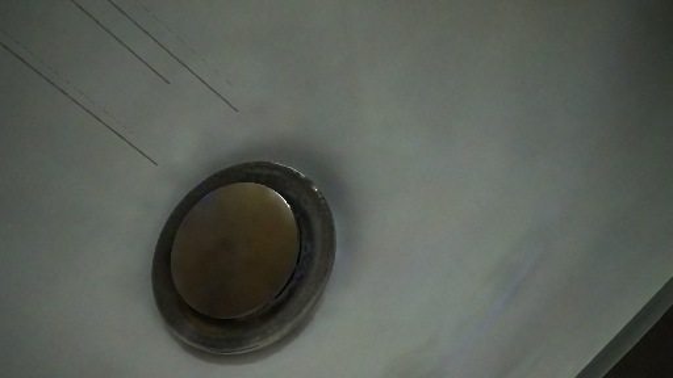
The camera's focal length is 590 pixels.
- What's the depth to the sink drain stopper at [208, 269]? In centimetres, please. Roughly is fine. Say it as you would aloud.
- sixteen centimetres
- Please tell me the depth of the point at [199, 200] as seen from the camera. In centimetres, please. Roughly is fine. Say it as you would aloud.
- eighteen centimetres
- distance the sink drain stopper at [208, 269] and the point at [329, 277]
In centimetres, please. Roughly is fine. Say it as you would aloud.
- three centimetres
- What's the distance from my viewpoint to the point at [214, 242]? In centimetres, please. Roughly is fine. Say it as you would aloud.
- sixteen centimetres
